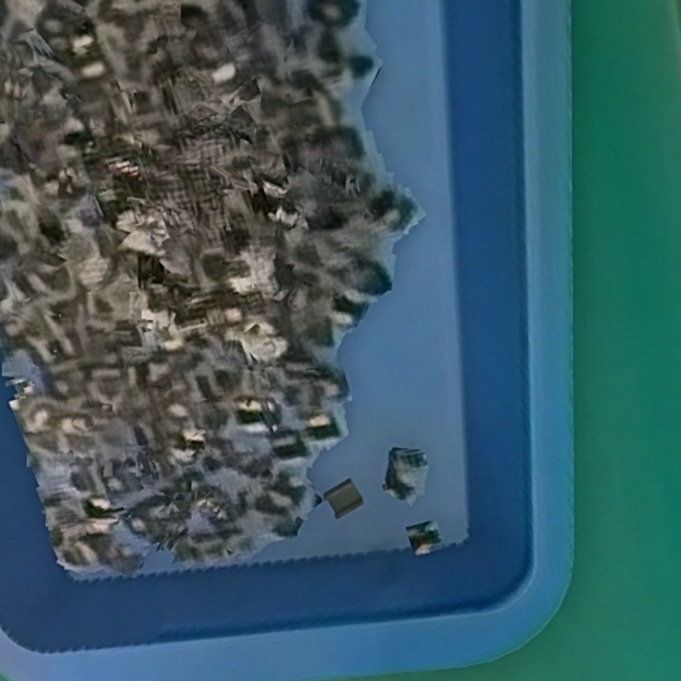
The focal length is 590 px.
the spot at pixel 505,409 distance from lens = 108mm
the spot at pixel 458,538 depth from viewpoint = 122mm
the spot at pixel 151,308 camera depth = 110mm
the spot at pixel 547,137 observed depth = 100mm
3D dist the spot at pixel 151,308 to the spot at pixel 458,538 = 78mm
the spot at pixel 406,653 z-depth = 106mm
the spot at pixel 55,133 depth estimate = 109mm
